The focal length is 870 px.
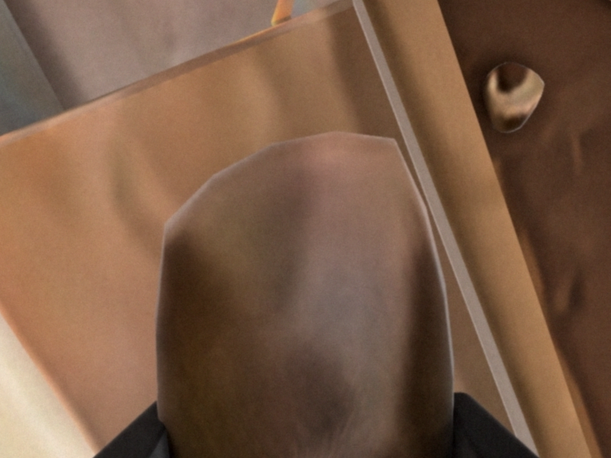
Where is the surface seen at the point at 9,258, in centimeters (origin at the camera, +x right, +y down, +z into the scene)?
(-5.6, 0.6, 16.7)

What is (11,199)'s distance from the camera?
0.161 metres

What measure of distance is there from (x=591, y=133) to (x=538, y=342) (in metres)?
0.108

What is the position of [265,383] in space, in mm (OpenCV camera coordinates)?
(-4, 16, 89)

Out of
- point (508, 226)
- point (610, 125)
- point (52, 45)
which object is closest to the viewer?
point (52, 45)

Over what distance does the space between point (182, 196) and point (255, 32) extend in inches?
4.09

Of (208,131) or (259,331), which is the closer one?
(259,331)

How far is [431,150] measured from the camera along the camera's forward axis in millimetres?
325

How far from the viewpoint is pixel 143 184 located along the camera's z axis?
16.0cm

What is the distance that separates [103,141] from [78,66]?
0.390 ft

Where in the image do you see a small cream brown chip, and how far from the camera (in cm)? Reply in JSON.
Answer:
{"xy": [509, 92], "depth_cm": 37.8}

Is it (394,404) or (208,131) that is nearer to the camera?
(394,404)

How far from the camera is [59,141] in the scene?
6.14 inches

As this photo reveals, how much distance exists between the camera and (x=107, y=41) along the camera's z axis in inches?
10.22

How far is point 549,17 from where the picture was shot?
1.253 feet

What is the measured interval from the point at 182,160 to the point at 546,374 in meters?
0.258

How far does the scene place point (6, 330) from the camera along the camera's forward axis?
0.670 feet

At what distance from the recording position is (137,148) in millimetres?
157
